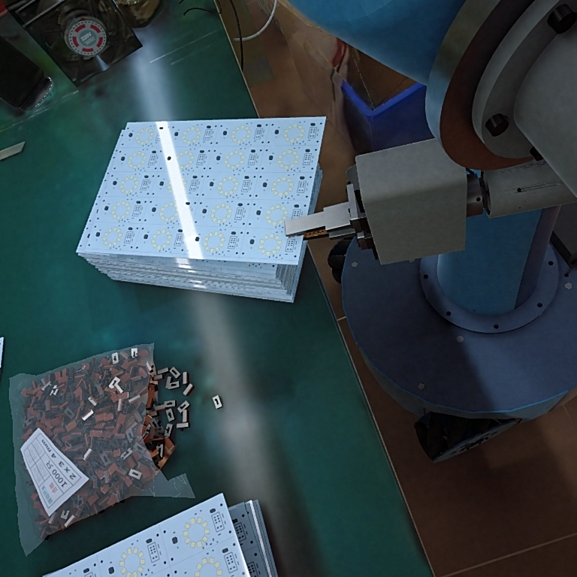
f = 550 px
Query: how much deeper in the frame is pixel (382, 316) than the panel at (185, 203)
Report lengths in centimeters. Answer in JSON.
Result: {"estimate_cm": 50.6}
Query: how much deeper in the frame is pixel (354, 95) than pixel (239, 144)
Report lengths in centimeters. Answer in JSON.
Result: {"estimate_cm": 68.0}
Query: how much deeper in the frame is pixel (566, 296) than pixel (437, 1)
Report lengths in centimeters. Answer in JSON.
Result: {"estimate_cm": 74.9}
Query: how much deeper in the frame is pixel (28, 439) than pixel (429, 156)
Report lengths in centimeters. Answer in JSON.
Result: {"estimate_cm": 16.7}
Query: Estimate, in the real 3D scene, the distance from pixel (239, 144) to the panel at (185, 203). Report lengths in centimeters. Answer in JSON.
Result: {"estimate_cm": 8.5}
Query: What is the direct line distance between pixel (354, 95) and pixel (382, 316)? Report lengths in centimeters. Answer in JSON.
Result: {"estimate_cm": 53.2}
